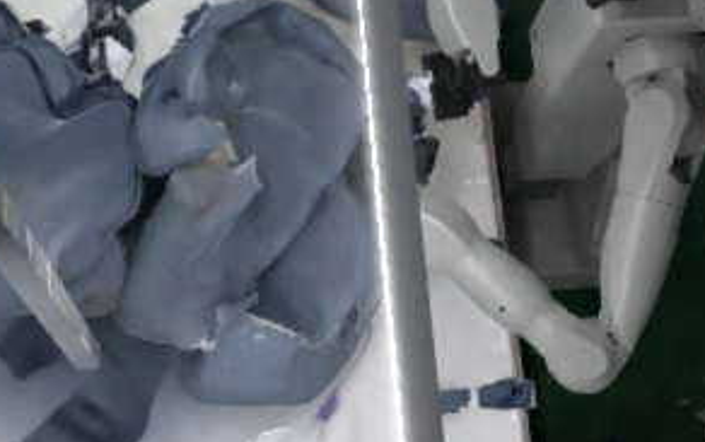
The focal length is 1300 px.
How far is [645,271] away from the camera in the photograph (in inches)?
85.23

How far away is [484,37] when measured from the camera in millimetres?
2168

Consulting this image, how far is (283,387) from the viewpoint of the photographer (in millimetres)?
2459

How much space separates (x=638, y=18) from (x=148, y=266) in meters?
0.940

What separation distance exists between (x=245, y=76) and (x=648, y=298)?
0.843 metres

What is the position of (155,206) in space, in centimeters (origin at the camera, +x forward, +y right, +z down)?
(237.8, -36.1, -2.7)

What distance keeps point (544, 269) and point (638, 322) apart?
3.201 ft

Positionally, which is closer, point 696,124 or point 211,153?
point 696,124

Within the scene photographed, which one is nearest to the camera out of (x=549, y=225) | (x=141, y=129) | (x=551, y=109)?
(x=141, y=129)

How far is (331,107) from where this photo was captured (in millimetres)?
2534

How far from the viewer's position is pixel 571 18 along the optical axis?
2.254 metres

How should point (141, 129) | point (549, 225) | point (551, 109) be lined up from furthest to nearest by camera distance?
point (549, 225)
point (551, 109)
point (141, 129)

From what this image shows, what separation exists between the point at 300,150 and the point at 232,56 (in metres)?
0.223

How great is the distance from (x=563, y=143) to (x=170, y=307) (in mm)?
892

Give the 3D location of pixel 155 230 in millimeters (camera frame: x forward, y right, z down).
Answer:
(2274, -345, 17)

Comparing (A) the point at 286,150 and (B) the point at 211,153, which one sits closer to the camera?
(B) the point at 211,153

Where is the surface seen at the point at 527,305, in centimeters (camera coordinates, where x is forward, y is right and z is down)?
(216.6, 28.9, 13.9)

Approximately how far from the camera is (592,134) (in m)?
2.642

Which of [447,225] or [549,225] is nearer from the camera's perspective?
[447,225]

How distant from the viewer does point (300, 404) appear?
2540mm

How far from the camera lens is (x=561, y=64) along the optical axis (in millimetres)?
2335

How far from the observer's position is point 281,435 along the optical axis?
8.355 ft

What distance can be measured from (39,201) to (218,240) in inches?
12.75
